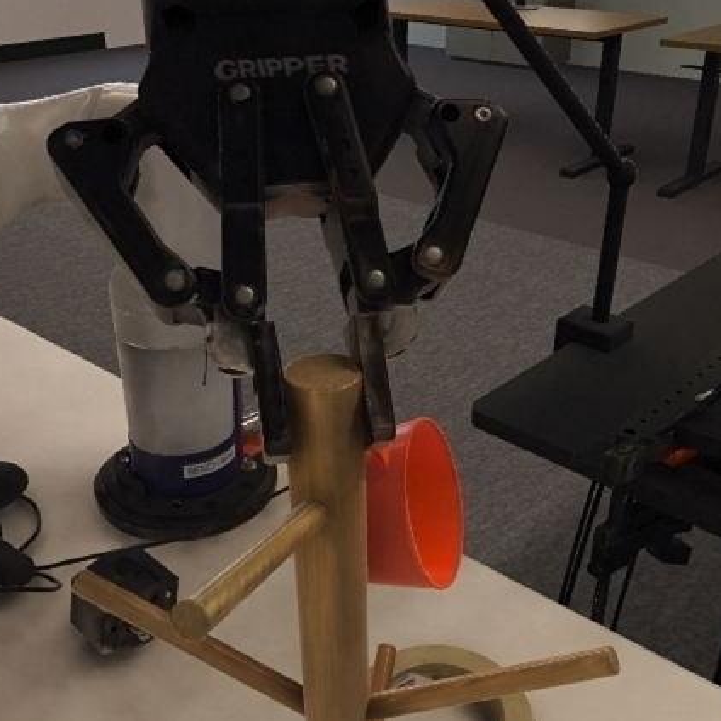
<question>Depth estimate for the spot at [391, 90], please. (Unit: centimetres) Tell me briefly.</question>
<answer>27.0 centimetres.</answer>
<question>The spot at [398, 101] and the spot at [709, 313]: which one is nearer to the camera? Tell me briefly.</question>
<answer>It looks like the spot at [398, 101] is nearer.</answer>
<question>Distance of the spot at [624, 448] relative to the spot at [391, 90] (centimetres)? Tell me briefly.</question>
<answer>Looks like 54.1 centimetres.</answer>
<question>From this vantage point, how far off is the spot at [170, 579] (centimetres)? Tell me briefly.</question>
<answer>Depth: 64.8 centimetres.</answer>
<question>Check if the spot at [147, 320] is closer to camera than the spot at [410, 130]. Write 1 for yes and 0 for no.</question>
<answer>0</answer>
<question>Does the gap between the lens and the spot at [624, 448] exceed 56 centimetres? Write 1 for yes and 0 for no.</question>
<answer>1</answer>
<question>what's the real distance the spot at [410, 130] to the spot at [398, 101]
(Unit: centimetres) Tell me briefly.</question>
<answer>Roughly 1.3 centimetres.</answer>
